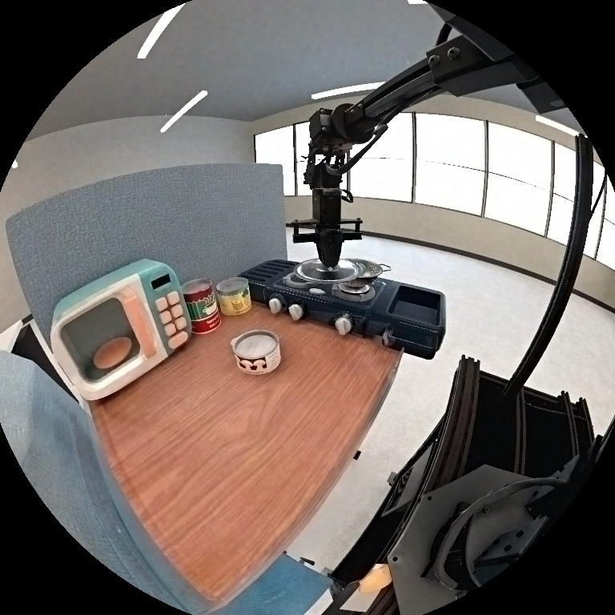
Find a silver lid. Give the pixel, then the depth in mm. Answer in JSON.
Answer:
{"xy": [315, 271], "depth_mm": 315}

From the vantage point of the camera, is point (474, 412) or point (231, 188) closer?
point (474, 412)

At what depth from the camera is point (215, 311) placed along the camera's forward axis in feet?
1.273

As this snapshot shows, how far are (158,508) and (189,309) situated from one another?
0.308 metres

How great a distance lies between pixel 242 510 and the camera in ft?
0.460

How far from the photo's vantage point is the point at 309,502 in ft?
0.495

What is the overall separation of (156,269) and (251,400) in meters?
0.223

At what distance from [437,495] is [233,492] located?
0.202m

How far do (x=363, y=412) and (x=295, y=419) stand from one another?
0.260 feet

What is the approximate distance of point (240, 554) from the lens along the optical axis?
10.1cm

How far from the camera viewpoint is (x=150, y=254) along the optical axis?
1.121ft

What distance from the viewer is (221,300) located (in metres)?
0.422

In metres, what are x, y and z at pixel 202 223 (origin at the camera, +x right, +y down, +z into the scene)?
(-0.221, -0.177, 0.422)

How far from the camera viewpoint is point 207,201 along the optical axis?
1.353 feet

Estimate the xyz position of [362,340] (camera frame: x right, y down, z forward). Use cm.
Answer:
(8.9, 5.4, 35.8)

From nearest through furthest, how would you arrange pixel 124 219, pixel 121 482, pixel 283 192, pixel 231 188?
pixel 121 482, pixel 124 219, pixel 231 188, pixel 283 192

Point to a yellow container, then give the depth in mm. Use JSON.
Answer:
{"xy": [240, 302], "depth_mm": 426}

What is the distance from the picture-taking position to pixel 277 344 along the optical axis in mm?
306

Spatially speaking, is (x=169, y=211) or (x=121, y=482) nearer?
(x=121, y=482)

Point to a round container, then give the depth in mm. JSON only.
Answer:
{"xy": [250, 346], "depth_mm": 316}
